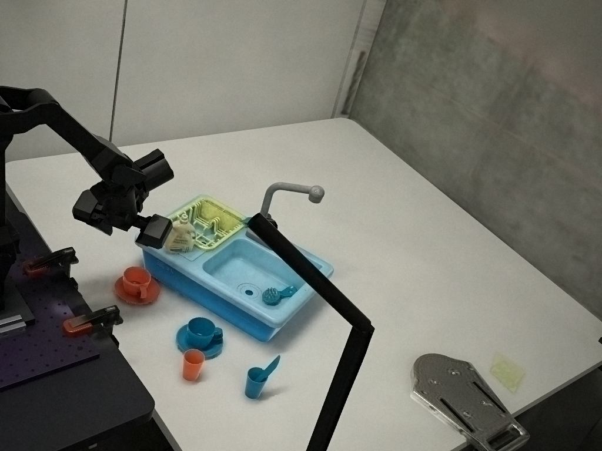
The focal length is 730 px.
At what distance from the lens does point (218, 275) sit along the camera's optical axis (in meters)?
1.647

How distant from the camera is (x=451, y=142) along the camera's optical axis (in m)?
2.249

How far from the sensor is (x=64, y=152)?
6.421ft

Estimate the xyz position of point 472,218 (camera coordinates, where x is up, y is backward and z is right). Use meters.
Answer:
(0.023, -2.229, 0.528)

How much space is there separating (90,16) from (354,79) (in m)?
1.008

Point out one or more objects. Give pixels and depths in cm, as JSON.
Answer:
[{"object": "grey toy tap", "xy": [315, 193], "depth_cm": 156.3}, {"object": "orange cup", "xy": [191, 359], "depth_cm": 144.3}, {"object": "grey metal mounting plate", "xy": [465, 394], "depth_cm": 157.0}, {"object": "yellow green dish basket", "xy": [221, 220], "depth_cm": 174.5}, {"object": "yellow sticky note", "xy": [509, 379], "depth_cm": 167.2}]

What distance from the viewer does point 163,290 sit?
1625 mm

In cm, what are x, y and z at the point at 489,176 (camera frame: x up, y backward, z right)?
(14.6, -215.9, 56.0)

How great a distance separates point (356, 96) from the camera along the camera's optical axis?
8.337 ft

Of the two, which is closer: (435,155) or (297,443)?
(297,443)

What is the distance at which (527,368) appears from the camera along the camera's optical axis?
1722mm

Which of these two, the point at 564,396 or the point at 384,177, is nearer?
the point at 564,396

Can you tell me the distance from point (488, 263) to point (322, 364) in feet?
2.328

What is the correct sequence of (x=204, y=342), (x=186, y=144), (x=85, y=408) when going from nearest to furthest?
(x=85, y=408) → (x=204, y=342) → (x=186, y=144)

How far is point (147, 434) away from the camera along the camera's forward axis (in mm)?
2091

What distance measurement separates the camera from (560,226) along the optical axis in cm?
200.3

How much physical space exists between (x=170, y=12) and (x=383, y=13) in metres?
0.788

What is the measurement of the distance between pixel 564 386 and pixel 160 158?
1098mm
